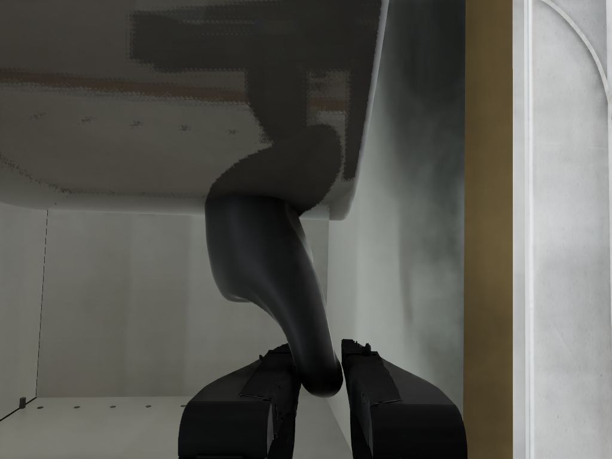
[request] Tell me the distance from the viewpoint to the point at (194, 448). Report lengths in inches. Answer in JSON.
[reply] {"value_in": 3.2}
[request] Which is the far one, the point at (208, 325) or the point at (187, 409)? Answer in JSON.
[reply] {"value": "point at (208, 325)"}
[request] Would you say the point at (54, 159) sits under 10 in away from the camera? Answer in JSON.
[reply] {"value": true}
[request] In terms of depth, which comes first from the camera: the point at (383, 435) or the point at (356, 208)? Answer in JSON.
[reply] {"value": "point at (383, 435)"}
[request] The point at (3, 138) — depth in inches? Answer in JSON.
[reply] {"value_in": 4.0}
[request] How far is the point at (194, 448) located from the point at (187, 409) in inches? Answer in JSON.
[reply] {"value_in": 0.3}
